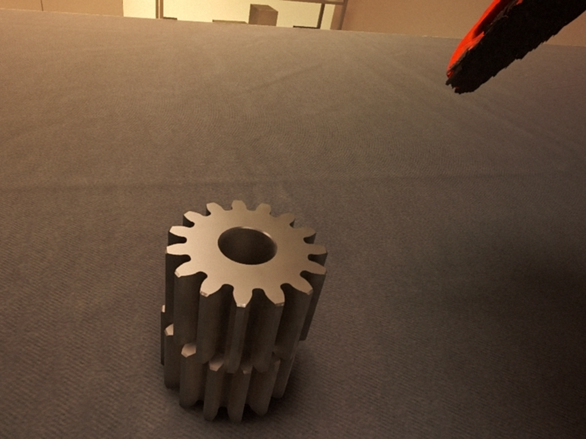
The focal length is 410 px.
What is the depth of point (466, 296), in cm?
17.6
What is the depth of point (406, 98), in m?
0.397
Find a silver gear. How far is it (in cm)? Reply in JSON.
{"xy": [233, 300], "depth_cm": 9.2}
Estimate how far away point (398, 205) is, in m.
0.232
